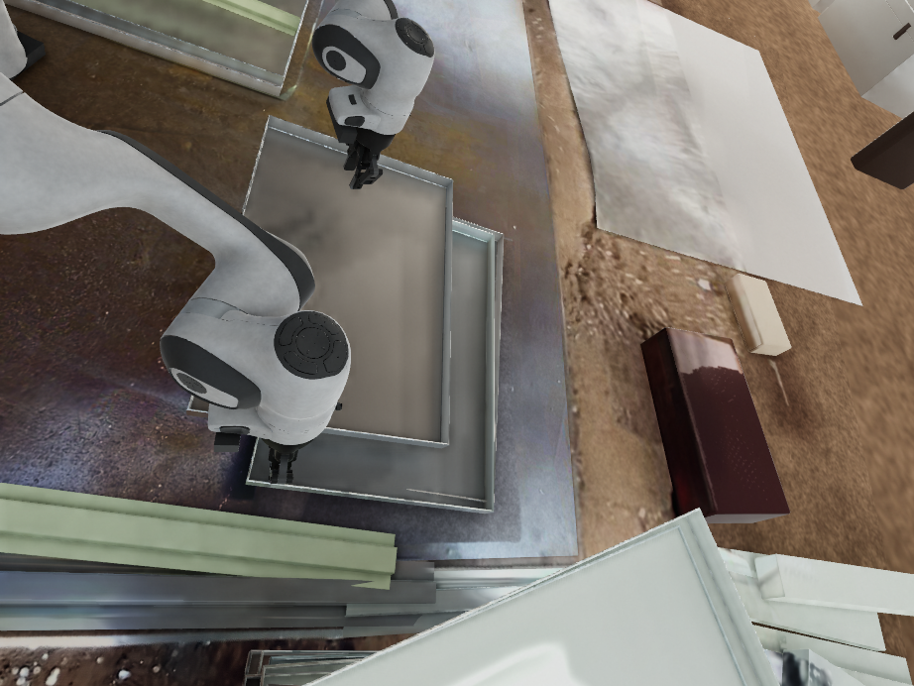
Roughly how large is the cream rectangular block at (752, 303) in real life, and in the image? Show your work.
Actual size: about 24.4 cm
Edge pixels: (741, 274), (772, 355)
Size in pixels = sqrt((772 - 741)^2 + (355 - 274)^2) = 87 px
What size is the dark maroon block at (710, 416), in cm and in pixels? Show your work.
Actual size: about 42.6 cm
Edge pixels: (690, 331), (736, 523)
Size in pixels = sqrt((736 - 690)^2 + (523 - 331)^2) = 197 px
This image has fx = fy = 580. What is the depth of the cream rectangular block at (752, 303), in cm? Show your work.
Distance = focal length * actual size / size in pixels = 580 * 24.4 / 87 = 162.7 cm
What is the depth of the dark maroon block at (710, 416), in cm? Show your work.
Distance = focal length * actual size / size in pixels = 580 * 42.6 / 197 = 125.4 cm
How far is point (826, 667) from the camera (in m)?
1.068
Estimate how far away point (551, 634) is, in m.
0.646
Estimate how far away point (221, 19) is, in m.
1.303
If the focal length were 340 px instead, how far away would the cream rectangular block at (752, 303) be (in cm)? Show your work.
Distance = focal length * actual size / size in pixels = 340 * 24.4 / 87 = 95.4 cm
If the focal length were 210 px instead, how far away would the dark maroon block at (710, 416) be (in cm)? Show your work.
Distance = focal length * actual size / size in pixels = 210 * 42.6 / 197 = 45.4 cm
